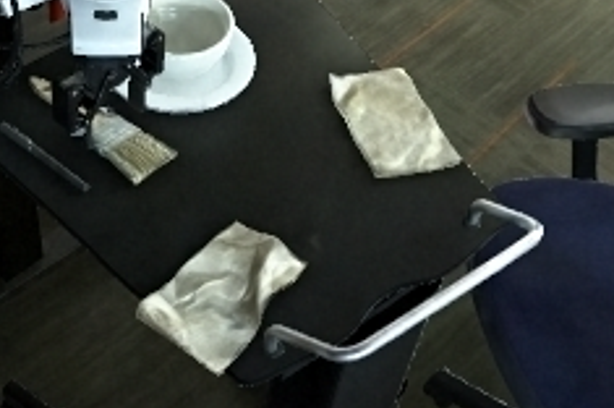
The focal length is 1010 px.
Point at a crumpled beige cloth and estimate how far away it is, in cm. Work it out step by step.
Position in the image: (226, 294)
Endpoints: (185, 261), (261, 319)
Span in the image = sqrt((261 - 185)^2 + (319 - 261)^2) = 96 px
Physical span: about 10.3 cm
Distance from the camera = focal length * physical span / span in the image = 1010 * 10.3 / 96 = 108.4 cm
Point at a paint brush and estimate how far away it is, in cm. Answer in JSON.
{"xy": [131, 153], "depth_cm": 113.4}
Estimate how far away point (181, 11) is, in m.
1.263
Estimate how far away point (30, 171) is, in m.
1.123
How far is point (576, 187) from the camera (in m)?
1.464
